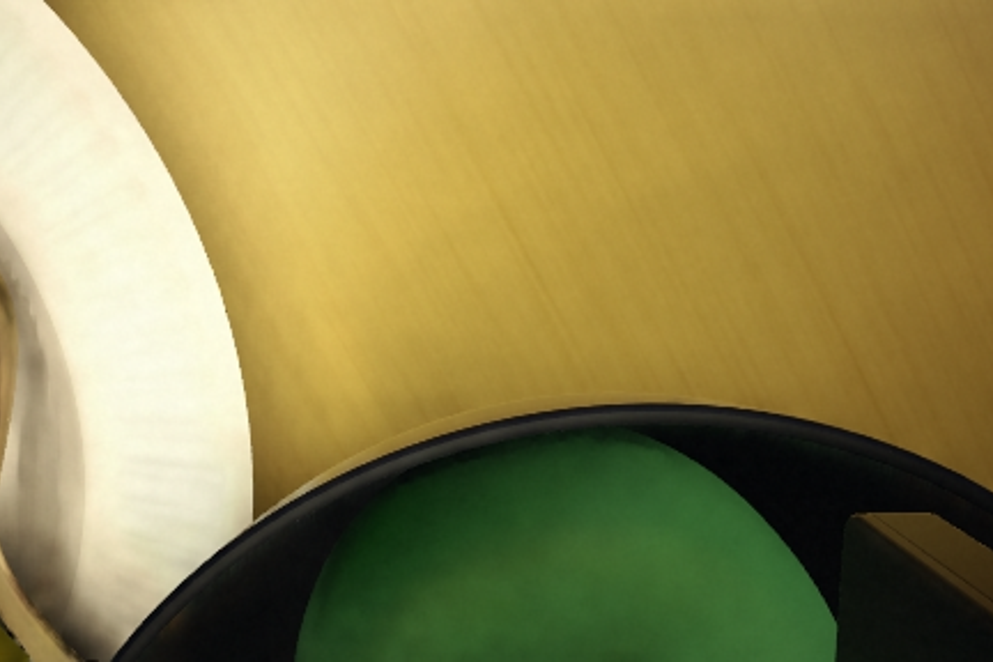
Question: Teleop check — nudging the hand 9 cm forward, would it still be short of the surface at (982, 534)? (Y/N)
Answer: N.

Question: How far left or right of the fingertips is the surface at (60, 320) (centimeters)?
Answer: Estimate: 5.6 cm left.

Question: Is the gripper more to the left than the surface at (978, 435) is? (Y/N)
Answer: Y.

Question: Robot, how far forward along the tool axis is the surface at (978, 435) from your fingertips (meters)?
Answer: Approx. 0.094 m.

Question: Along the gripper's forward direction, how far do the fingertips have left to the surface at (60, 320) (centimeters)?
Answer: Roughly 7.9 cm.

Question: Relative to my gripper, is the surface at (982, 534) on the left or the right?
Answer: Right, I think.

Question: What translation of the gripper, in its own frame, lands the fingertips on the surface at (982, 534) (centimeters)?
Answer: You'd move 8.5 cm right, 1.0 cm down and 3.9 cm forward.

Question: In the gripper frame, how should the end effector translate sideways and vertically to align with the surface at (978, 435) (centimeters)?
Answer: Aligning the claw with the surface at (978, 435) in the gripper's frame takes 11.5 cm right and 1.0 cm down.

